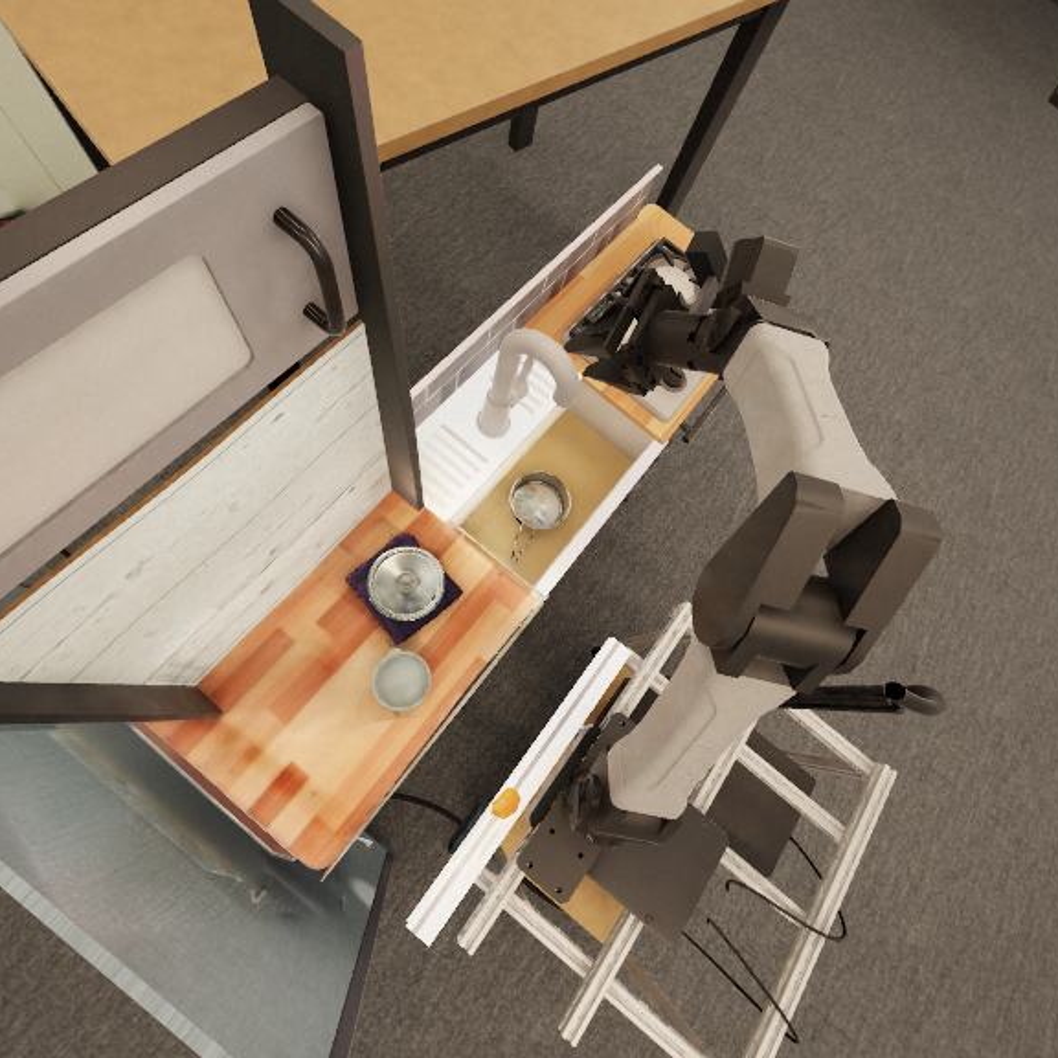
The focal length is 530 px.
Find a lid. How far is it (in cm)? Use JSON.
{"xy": [410, 581], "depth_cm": 64.8}
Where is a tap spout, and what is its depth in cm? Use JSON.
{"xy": [531, 348], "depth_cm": 55.1}
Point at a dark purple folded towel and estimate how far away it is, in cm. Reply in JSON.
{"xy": [388, 625], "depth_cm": 64.1}
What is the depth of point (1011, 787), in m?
1.308
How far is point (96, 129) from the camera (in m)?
0.561
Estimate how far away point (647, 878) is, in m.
0.600
